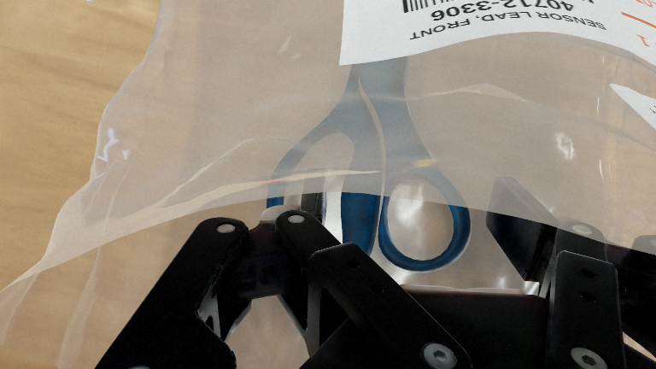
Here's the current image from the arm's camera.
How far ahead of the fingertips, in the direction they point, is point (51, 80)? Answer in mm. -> 38 mm
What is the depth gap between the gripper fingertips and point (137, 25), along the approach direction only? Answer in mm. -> 59 mm
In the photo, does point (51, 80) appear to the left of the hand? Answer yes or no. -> yes
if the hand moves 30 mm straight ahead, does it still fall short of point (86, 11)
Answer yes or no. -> yes
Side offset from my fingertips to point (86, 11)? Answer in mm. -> 146 mm left
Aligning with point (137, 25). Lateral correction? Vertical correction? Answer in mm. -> 121 mm left; 57 mm up
